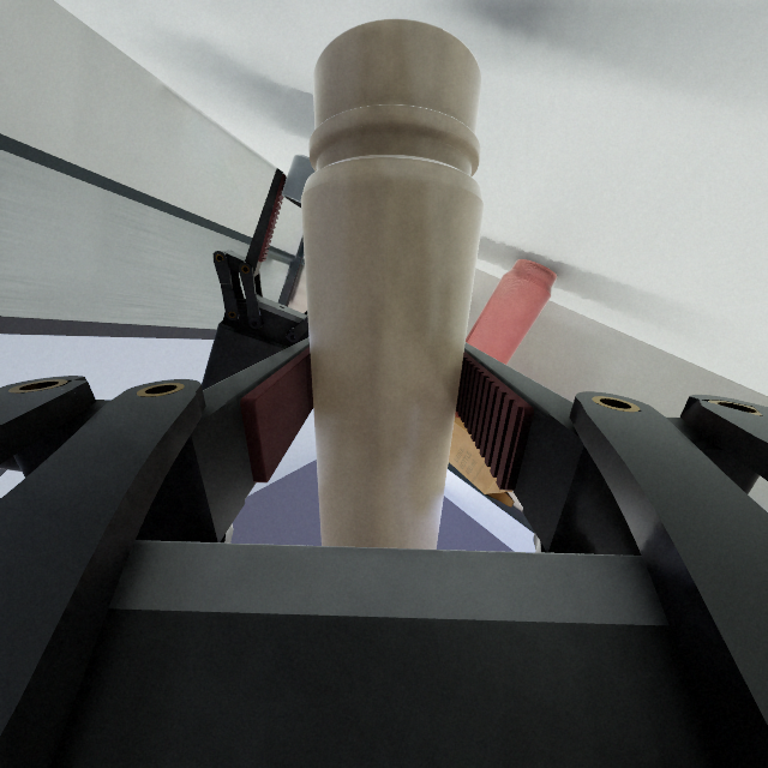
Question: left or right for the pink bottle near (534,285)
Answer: right

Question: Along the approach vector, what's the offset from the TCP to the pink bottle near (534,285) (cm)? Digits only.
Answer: 18

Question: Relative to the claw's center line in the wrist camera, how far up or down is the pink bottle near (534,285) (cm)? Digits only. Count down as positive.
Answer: -4

